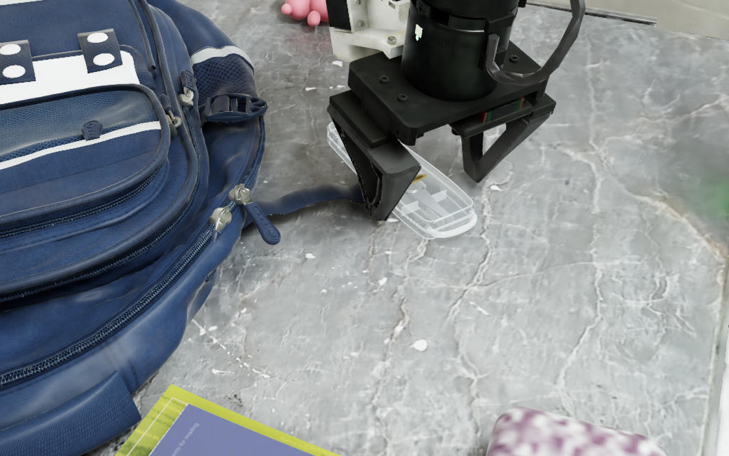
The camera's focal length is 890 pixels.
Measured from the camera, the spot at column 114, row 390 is 42.1 centimetres away.
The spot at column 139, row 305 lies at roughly 44.3 centimetres from the camera.
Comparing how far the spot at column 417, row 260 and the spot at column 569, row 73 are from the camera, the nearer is the spot at column 417, row 260.
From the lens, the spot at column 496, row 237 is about 56.2 centimetres away.
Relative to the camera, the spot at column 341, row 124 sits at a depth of 51.3 centimetres.
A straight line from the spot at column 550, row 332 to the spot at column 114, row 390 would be 23.6 centimetres long.
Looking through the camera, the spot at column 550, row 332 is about 49.7 centimetres away.
